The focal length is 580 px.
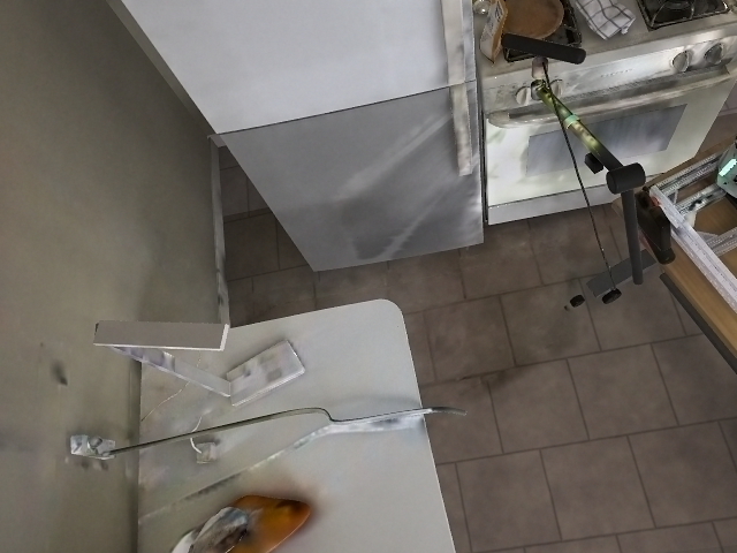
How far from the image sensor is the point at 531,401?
7.069 ft

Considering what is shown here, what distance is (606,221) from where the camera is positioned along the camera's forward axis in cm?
236.6

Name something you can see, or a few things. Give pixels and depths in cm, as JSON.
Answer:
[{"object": "dried mango bag", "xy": [494, 37], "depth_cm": 156.8}, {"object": "broiler drawer", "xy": [577, 199], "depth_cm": 227.4}, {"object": "white checkered towel", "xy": [608, 10], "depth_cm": 159.2}, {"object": "desk lamp", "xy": [264, 368], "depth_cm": 160.0}, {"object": "fridge door", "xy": [357, 190], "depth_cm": 190.5}]

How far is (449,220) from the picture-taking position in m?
2.141

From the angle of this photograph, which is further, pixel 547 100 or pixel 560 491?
pixel 560 491

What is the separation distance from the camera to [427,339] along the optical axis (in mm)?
2326

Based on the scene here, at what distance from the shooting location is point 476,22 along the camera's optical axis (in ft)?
5.630

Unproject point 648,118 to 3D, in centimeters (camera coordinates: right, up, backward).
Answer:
(88.6, 50.0, -183.4)

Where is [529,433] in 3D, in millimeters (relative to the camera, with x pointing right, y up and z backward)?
(584, -572, -2113)

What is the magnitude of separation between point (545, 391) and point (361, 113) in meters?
1.248

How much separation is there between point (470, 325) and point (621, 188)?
4.099 feet

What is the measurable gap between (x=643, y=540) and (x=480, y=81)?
156.4 centimetres

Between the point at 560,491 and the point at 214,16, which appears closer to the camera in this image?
the point at 214,16

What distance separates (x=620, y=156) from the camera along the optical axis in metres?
2.018

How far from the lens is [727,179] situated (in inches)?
59.50

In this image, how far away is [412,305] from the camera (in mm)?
2393

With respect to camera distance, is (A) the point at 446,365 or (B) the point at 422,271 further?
(B) the point at 422,271

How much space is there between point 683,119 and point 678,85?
0.627 feet
